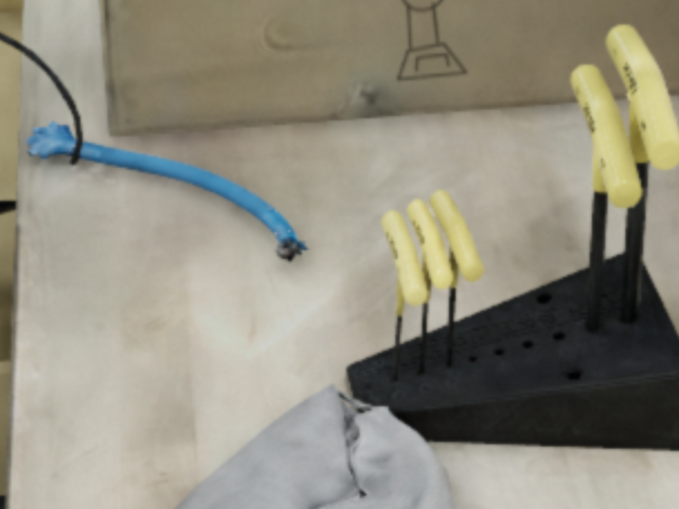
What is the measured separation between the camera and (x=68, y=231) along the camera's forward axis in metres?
1.415

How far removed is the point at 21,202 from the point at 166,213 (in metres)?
0.101

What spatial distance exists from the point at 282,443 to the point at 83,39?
0.545 m

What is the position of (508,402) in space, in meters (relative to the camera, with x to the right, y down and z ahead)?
(0.098, 0.086, 1.209)

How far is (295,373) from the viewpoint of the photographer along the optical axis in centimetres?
128.1

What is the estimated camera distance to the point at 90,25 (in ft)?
5.402

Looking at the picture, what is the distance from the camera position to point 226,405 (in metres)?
1.259

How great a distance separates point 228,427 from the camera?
124.1cm

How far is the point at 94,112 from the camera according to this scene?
5.051 ft

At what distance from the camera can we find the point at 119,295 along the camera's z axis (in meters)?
1.353

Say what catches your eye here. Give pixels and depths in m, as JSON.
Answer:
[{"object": "thin blue tube", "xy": [148, 166], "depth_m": 1.462}]

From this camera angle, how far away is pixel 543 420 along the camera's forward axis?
1.211 metres

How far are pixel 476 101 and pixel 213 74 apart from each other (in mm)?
192

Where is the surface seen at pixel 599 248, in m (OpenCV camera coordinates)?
(0.150, -0.003, 1.206)
